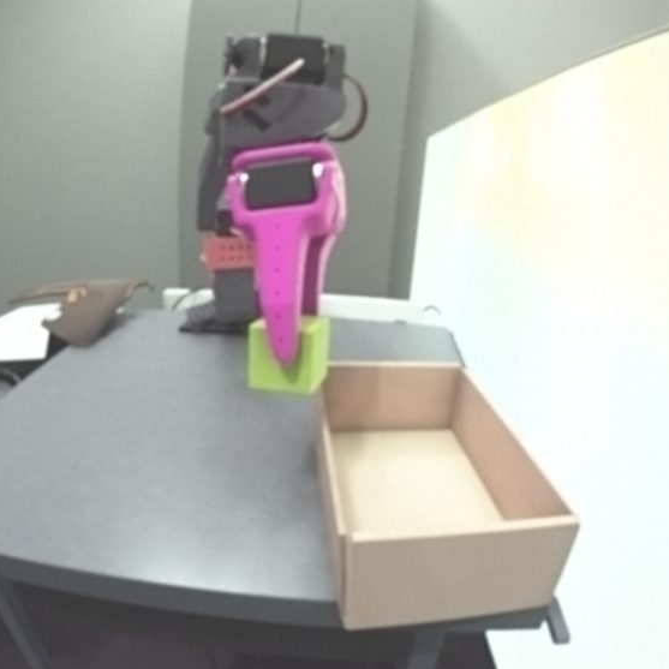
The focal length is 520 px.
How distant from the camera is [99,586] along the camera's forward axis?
212 millimetres

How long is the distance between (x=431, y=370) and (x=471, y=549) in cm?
16.5

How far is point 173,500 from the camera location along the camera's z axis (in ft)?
0.877

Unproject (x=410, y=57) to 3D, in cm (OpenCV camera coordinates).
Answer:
(25.7, -109.2, 181.8)

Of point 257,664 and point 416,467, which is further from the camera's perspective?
point 257,664

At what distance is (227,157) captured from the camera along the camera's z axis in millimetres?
245

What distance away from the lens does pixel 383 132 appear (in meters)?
1.925

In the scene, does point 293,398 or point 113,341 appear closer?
point 293,398

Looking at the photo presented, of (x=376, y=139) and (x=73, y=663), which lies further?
(x=376, y=139)

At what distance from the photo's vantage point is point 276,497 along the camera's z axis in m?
0.274

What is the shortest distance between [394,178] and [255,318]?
160.2 centimetres

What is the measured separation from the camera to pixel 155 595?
0.210 metres

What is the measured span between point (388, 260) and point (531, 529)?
195.0cm

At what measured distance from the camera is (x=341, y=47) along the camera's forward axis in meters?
0.255

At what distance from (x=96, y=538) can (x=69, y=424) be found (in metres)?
0.137

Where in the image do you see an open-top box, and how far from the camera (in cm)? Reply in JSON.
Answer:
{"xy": [442, 550], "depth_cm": 17.6}

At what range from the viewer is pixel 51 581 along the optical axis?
0.705ft

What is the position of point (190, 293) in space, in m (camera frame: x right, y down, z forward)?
(-0.193, -0.059, 0.680)
